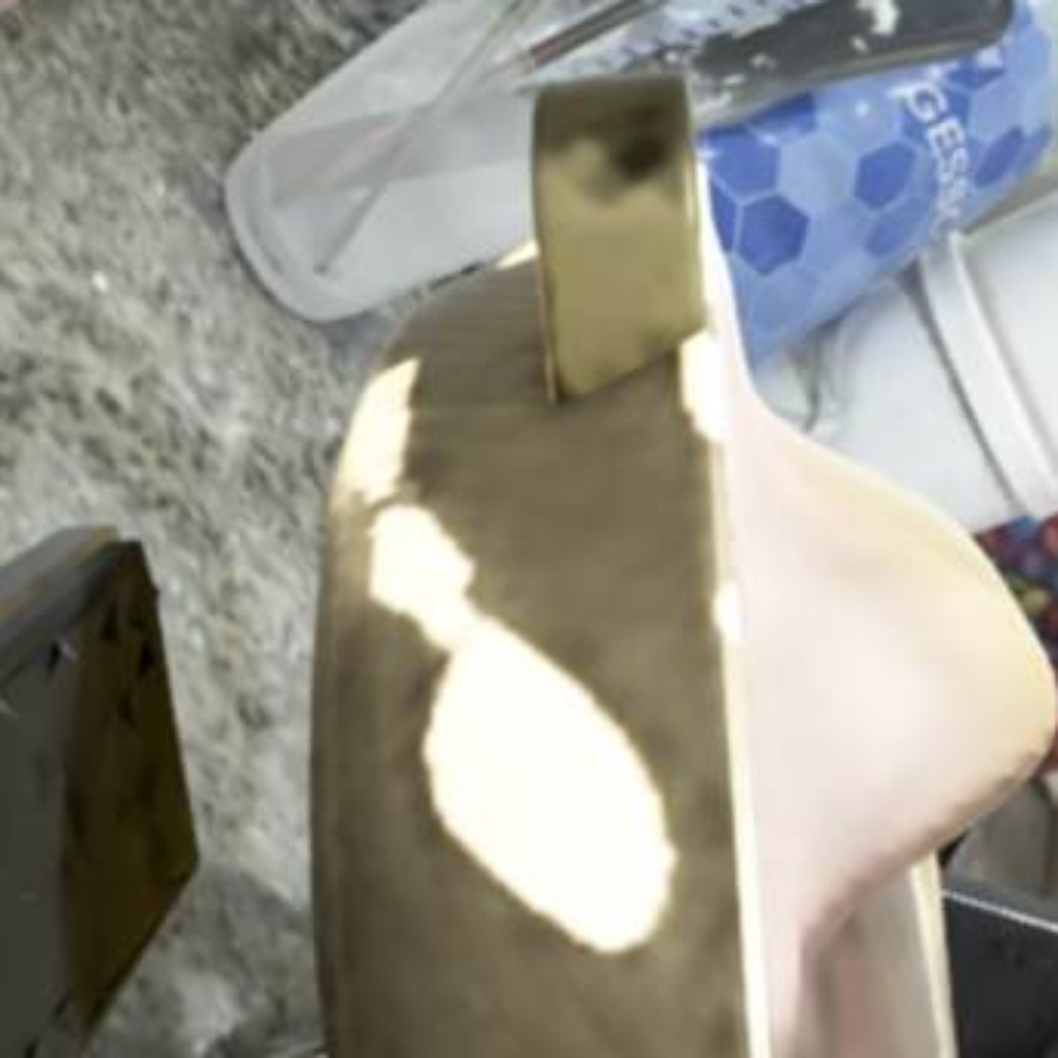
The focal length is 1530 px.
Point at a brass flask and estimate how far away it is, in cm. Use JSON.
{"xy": [570, 521], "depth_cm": 5.8}
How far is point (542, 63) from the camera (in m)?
0.376
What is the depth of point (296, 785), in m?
0.306
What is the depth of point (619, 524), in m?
0.057
